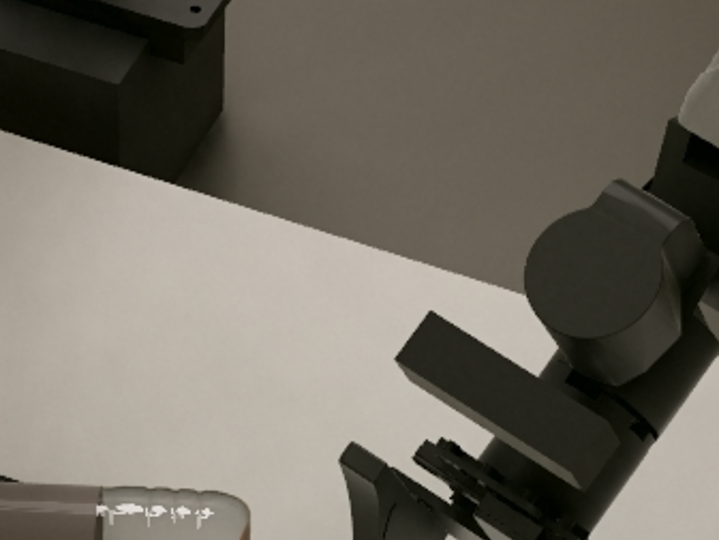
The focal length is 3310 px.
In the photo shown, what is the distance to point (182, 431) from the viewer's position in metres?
1.56

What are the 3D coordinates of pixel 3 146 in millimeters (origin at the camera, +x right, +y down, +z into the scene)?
(-181, -62, 1689)

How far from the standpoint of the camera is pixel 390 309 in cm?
162.0

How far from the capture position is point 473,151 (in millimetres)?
1900

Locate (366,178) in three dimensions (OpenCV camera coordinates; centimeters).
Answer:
(0.4, -5.2, 188.0)

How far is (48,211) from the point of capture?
5.440 ft

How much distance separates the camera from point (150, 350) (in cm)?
159.4

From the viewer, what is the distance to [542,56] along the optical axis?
77.17 inches

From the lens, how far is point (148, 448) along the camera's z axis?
154.9 cm

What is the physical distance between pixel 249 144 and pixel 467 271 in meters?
0.16

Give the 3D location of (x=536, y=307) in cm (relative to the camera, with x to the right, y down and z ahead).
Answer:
(7.1, 1.5, 132.2)

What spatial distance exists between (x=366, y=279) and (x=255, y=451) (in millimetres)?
126

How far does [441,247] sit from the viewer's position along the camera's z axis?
1844 millimetres

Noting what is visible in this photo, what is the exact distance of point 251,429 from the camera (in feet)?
5.12
